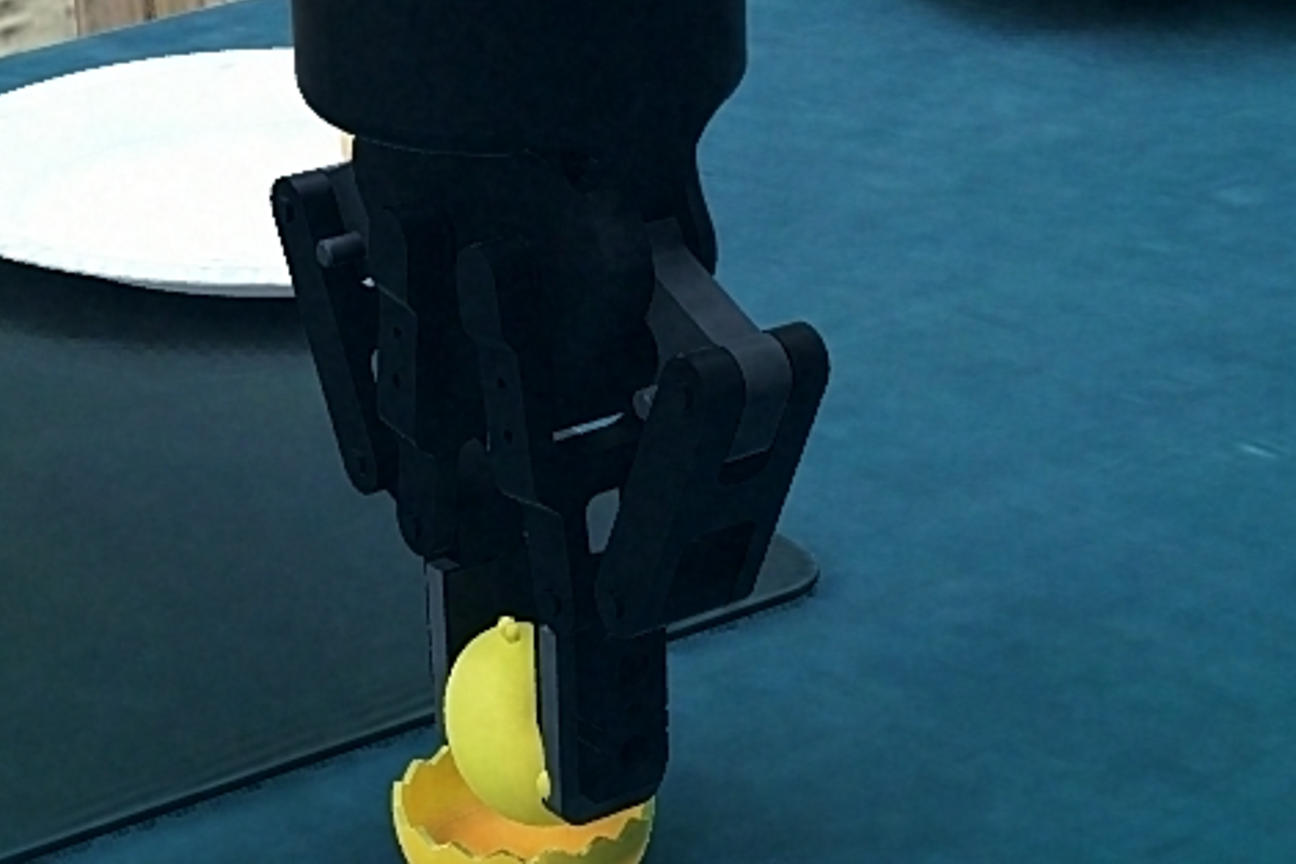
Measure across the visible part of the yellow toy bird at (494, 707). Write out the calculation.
True span ≈ 3.3 cm
Edges: (482, 632), (513, 819)
Span in the image = √((513 − 482)² + (819 − 632)²) = 190 px
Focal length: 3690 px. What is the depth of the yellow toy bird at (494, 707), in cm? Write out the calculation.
Depth = focal length × true span / span in the image = 3690 × 3.3 / 190 = 64.1 cm
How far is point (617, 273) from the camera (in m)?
0.584
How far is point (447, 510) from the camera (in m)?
0.647
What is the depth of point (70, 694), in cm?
73.6
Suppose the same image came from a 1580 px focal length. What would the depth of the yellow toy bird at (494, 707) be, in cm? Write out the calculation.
Depth = focal length × true span / span in the image = 1580 × 3.3 / 190 = 27.4 cm
